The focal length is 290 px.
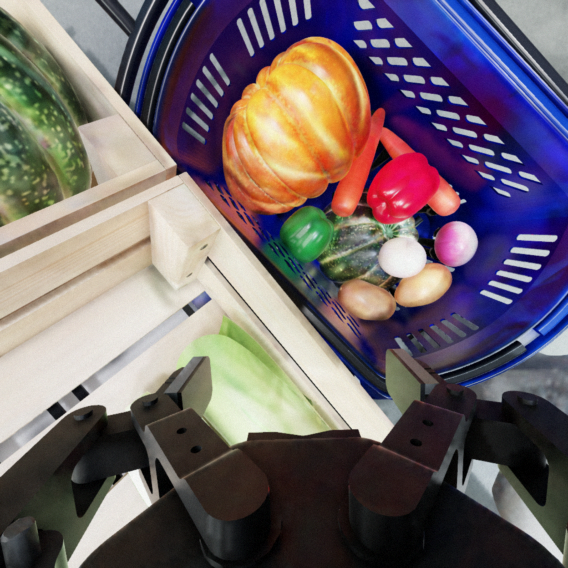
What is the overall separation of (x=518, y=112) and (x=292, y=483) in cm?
35.1

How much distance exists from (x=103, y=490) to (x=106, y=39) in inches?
34.09

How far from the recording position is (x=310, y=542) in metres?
0.051

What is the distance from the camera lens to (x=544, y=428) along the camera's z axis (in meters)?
0.076

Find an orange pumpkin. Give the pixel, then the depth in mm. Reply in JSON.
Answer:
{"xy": [301, 128], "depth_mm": 313}

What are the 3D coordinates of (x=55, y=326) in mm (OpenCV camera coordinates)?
(-205, 38, 262)

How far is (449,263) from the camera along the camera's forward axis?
41.8 cm

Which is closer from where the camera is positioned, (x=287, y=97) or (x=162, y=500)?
(x=162, y=500)

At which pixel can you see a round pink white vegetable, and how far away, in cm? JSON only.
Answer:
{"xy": [453, 246], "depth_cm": 40.1}

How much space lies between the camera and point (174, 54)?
28.0 cm

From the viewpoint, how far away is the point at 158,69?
281 millimetres

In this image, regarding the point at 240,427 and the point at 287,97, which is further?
the point at 287,97

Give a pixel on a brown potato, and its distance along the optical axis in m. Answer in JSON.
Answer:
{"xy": [417, 295], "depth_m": 0.408}

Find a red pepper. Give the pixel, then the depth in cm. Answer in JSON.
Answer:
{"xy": [389, 206], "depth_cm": 38.9}

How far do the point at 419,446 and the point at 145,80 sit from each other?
1.190ft

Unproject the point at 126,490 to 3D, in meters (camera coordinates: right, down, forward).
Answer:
(-0.136, 0.178, 0.251)

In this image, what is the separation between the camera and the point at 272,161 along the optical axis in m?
0.329

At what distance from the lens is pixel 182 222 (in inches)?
7.55

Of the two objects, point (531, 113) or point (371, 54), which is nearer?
point (531, 113)

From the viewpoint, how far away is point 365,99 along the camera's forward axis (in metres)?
0.334

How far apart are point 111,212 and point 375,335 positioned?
34.3 cm
